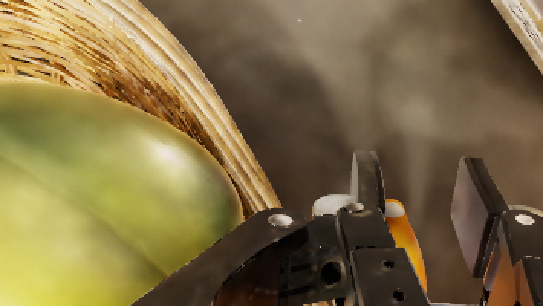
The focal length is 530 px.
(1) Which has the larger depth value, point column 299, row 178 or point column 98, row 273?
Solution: point column 299, row 178
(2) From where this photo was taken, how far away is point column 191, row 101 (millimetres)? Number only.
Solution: 143
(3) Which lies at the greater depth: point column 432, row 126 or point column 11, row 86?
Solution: point column 432, row 126
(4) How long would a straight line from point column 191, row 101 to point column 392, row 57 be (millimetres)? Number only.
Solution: 88
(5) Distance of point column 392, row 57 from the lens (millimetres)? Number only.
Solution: 198
